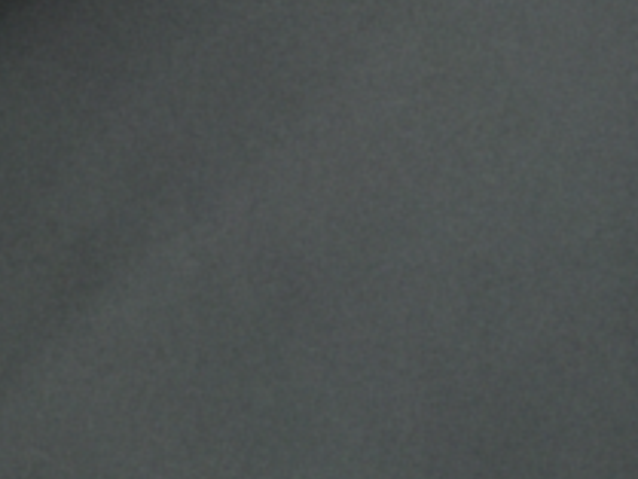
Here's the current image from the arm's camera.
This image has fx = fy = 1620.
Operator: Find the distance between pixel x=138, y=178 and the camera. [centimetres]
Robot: 81.1
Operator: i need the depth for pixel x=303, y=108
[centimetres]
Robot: 80.9
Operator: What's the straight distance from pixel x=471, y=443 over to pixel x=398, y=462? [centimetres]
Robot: 3.9
